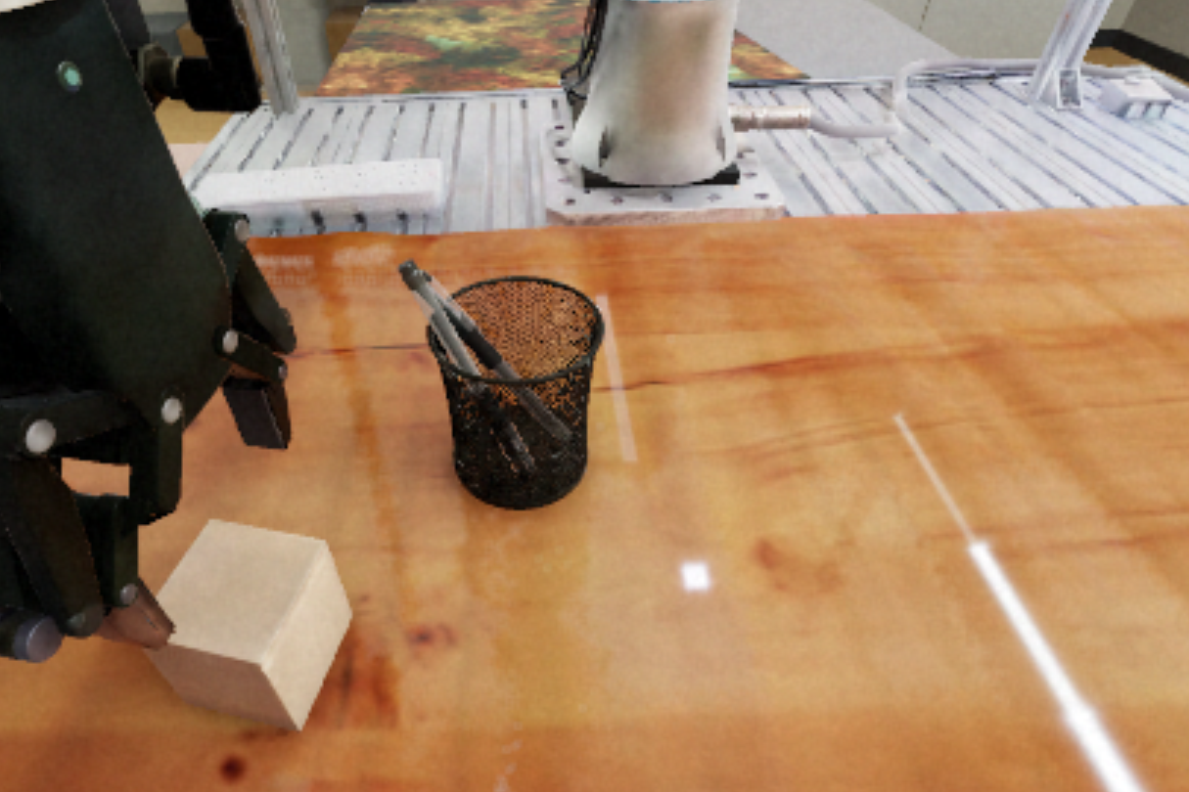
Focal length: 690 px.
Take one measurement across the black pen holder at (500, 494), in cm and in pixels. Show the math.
Physical span ≈ 7.4 cm
Edge pixels: (446, 393), (589, 393)
Span in the image = 589 - 446 = 143 px
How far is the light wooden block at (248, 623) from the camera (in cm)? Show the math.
Physical span ≈ 8.1 cm
Edge pixels: (226, 712), (273, 530)
Span in the image = √((273 - 226)² + (712 - 530)²) = 188 px
Depth = focal length · physical span / span in the image = 690 · 8.1 / 188 = 29.7 cm
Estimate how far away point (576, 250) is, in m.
0.60
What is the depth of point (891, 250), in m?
0.59
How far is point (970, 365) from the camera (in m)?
0.47
